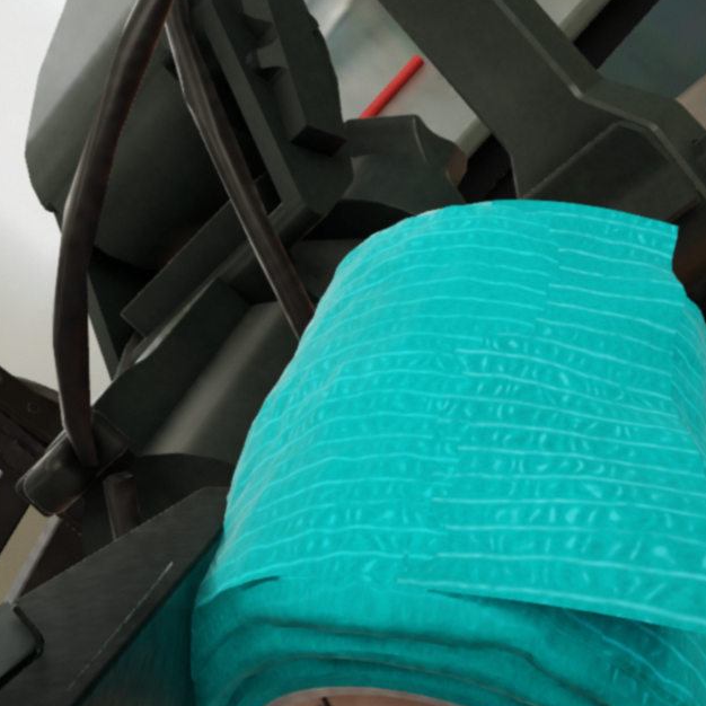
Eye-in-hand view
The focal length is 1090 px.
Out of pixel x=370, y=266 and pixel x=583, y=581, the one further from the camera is pixel x=370, y=266.
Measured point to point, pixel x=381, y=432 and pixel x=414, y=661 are 1.8 centimeters apart.
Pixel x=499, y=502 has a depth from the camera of 7.8 centimeters.
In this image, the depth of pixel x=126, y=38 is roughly 16.3 centimeters.
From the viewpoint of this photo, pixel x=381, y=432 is 8.6 centimeters away.
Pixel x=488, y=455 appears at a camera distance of 8.2 centimeters.
